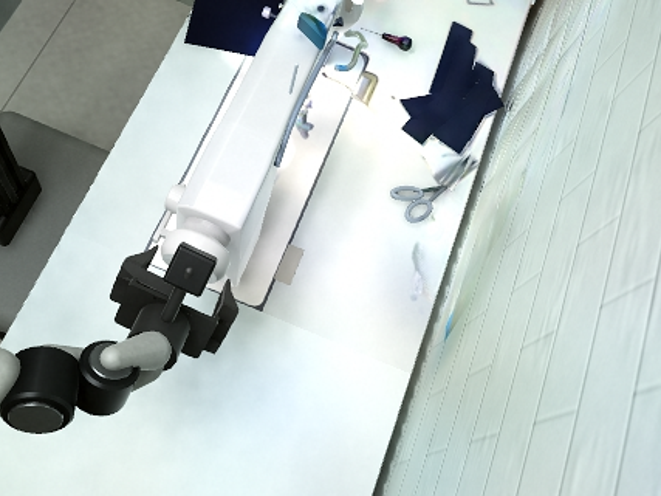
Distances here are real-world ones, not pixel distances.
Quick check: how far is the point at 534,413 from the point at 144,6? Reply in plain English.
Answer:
The real-world distance between the point at 534,413 and the point at 144,6 is approximately 181.8 cm.
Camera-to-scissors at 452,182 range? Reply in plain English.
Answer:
The distance from the camera to the scissors at 452,182 is 115.1 cm.
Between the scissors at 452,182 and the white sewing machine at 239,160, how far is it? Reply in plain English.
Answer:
Straight-line distance, the white sewing machine at 239,160 to the scissors at 452,182: 41.9 cm.
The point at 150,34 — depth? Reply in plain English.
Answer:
The range from the camera to the point at 150,34 is 203.6 cm.
